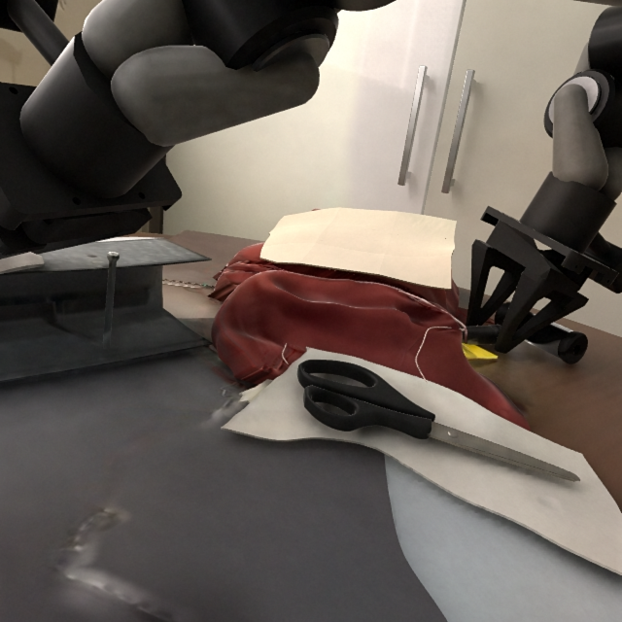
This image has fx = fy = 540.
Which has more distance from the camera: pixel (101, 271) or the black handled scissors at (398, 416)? Pixel (101, 271).
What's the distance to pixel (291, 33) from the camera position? 21.3 centimetres.
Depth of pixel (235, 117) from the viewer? 22.7 centimetres.
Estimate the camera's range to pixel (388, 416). 28.8 centimetres.
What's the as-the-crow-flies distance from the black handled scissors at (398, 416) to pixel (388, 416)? 0.6 centimetres.
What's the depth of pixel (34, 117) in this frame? 22.9 centimetres.
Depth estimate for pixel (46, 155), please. 23.2 centimetres.
